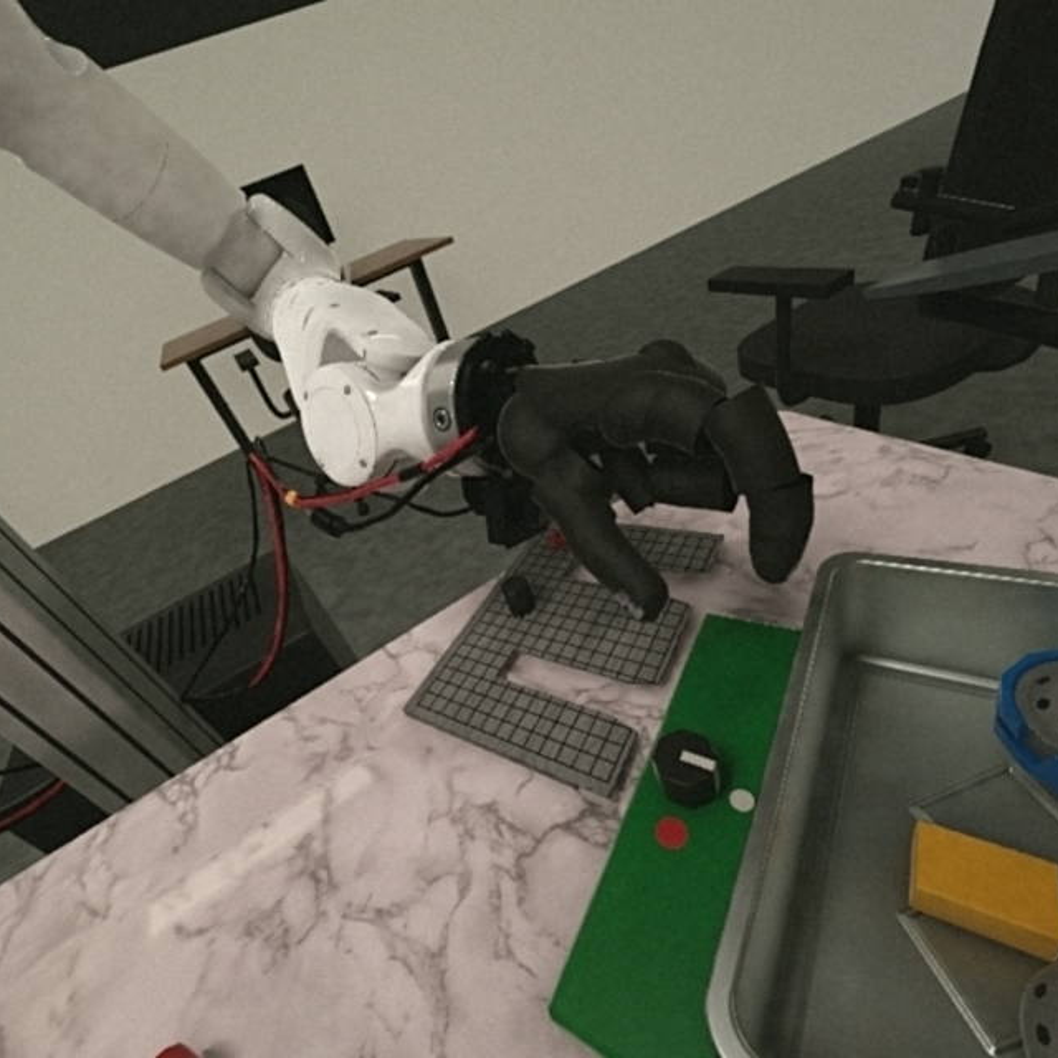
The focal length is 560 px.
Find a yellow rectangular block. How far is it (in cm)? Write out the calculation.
Pixel: (977, 901)
Edge pixels: (976, 932), (1004, 846)
Size in pixels = sqrt((1004 - 976)**2 + (932 - 846)**2) = 90 px
Actual size ~ 3.3 cm
Distance = focal length * actual size / size in pixels = 560 * 3.3 / 90 = 20.5 cm
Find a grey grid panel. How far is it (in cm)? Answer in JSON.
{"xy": [526, 716], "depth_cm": 38.5}
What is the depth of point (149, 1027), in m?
0.313
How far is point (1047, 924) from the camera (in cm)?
19.3
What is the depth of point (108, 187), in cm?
42.9
